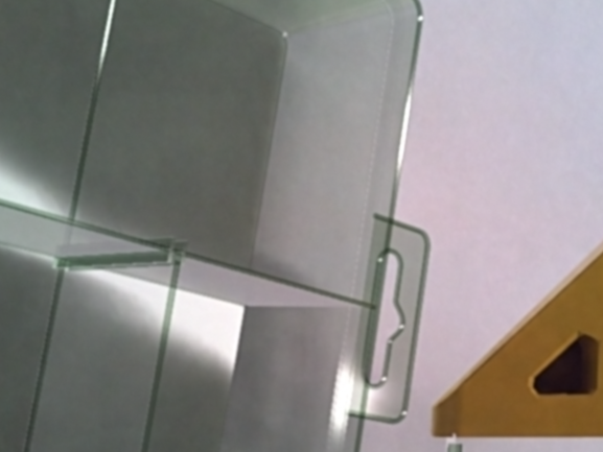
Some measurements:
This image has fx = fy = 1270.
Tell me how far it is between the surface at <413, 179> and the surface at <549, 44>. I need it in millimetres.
Best guess: 67 mm.

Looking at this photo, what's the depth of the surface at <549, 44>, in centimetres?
About 34.8 cm.

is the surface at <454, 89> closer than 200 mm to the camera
no

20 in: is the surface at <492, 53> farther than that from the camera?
no

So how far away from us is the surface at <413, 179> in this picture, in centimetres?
Roughly 31.2 cm from the viewpoint.

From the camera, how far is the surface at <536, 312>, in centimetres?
It's about 11.2 cm away.

